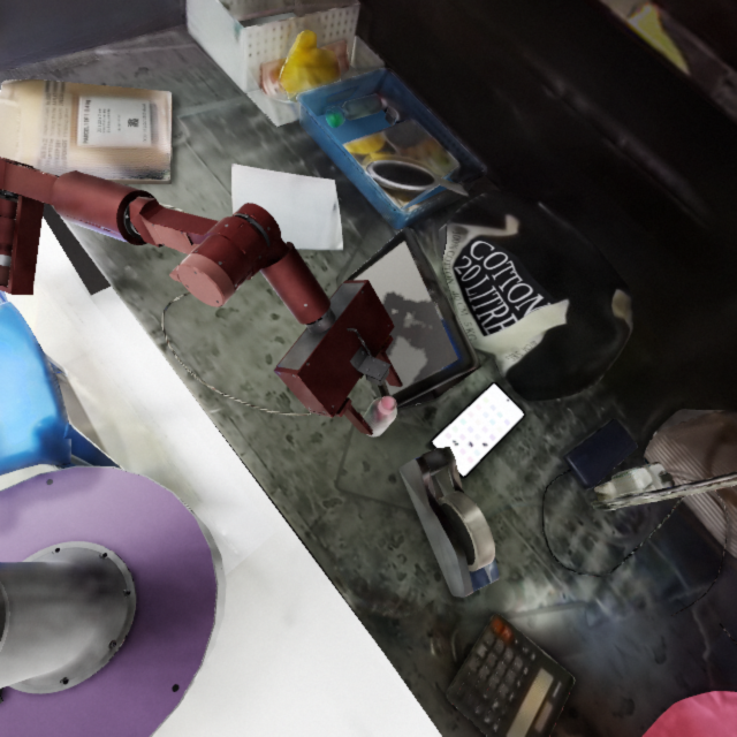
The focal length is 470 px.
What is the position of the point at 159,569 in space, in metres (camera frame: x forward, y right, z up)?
(0.947, -0.424, -0.407)

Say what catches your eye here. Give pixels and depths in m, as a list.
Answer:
- calculator [499, 669]: 0.619 m
- black cotton bag [539, 333]: 0.753 m
- smartphone [472, 448]: 0.743 m

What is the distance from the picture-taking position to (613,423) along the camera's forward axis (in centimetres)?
80.6

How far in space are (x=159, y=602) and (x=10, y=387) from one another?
0.516 meters

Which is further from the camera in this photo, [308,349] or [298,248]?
[298,248]

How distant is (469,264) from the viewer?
0.811 m

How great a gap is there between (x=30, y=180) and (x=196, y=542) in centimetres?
72.9

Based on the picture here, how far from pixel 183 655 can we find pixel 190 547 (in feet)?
0.640

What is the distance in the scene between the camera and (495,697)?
0.606m

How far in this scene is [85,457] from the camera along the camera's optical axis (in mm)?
1024

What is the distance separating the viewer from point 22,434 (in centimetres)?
87.1

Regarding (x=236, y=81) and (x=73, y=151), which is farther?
(x=236, y=81)

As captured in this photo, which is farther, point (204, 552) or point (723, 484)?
point (204, 552)

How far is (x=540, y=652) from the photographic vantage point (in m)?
0.638

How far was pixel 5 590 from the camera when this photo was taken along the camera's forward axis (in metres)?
0.564

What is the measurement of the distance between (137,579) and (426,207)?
3.048 ft

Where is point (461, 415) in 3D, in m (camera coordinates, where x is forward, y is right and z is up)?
(0.762, 0.151, -0.076)

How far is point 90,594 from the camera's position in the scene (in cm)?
79.7
